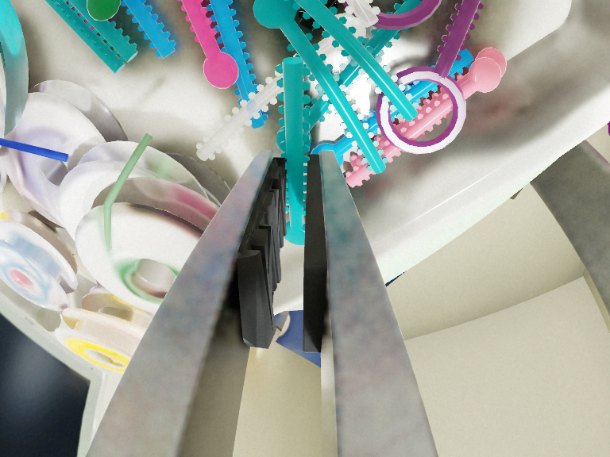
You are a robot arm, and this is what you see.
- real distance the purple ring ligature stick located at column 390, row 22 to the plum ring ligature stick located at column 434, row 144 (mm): 38
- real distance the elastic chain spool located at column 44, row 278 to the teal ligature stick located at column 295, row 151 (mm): 115
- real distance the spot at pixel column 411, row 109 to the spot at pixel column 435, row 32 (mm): 25
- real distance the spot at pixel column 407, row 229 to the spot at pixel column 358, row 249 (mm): 55
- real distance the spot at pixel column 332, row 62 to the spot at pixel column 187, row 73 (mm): 42
